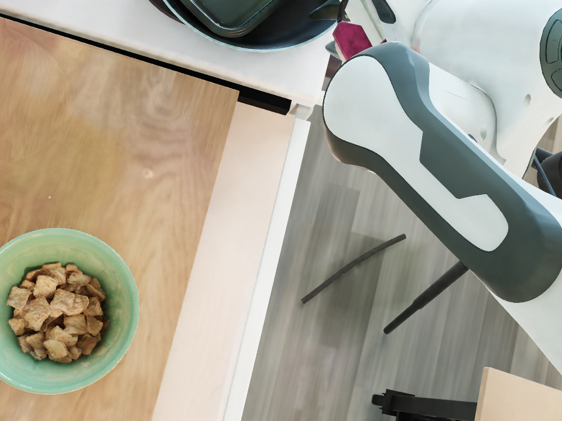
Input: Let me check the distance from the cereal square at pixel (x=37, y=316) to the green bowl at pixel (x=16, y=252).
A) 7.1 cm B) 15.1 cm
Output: A
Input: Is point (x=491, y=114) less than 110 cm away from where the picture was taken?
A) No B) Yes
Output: B
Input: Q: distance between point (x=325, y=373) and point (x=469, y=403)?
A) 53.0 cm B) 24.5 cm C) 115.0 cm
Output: A
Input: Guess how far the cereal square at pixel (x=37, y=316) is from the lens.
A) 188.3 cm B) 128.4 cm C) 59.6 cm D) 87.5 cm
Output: D
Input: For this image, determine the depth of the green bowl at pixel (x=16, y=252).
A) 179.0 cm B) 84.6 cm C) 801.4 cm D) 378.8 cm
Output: B
